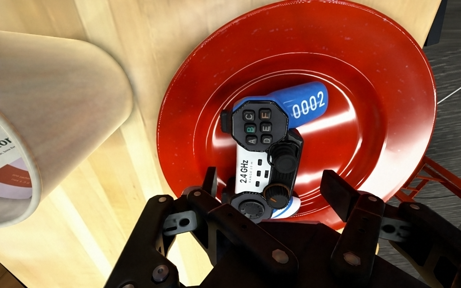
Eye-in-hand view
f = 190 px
whats the distance to point [72, 246] from the gripper fingers
(Unit: mm) Just the number.
347
Determine the left-right offset of point [153, 160] from the fingertips. (Unit: mm) Just the number. Positive means right.
-124
fingers to point [23, 20] how far
(Unit: mm) Just the number.
240
Is point [153, 160] beyond where the jaws end up after a 100 mm advance along their pointing direction? (yes/no)
no
